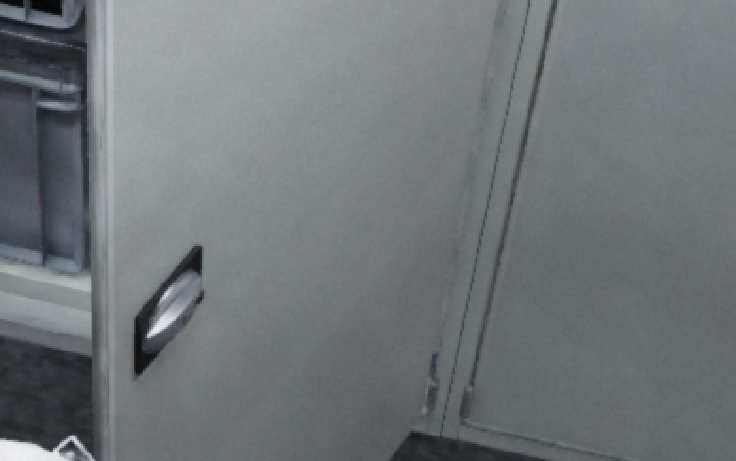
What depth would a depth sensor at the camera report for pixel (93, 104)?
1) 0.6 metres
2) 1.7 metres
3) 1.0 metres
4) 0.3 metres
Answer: 2)
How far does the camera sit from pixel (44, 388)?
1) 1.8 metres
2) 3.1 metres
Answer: 2)
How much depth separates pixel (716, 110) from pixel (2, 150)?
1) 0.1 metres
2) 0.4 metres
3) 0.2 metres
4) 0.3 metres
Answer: 2)
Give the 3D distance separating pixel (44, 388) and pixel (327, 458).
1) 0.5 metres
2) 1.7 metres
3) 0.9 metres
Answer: 1)
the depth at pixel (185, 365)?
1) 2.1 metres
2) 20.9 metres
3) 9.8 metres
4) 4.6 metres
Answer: 1)
